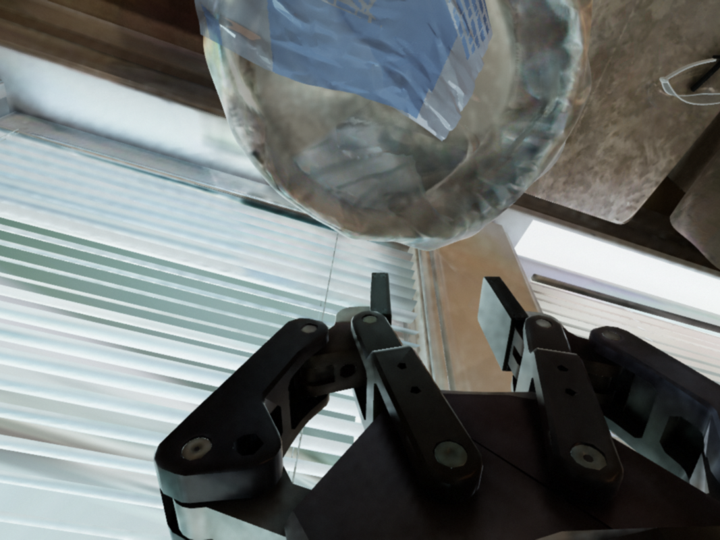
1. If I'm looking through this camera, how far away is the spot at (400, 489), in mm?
72 millimeters
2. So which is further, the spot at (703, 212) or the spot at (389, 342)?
the spot at (703, 212)
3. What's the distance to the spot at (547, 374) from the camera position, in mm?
94 millimeters
